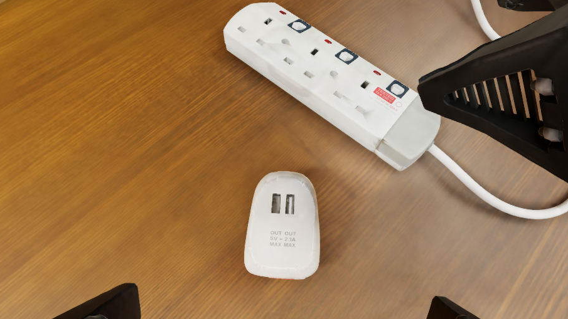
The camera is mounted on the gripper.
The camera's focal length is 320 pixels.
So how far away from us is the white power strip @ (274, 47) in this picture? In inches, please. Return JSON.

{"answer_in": 11.3}

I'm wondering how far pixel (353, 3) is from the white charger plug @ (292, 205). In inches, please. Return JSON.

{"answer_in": 9.8}

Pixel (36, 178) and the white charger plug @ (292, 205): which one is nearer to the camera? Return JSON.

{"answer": "white charger plug @ (292, 205)"}

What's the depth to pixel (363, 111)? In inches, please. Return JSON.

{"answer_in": 10.5}

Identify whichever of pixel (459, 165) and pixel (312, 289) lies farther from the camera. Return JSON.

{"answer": "pixel (459, 165)"}

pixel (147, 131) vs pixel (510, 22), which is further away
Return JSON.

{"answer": "pixel (510, 22)"}

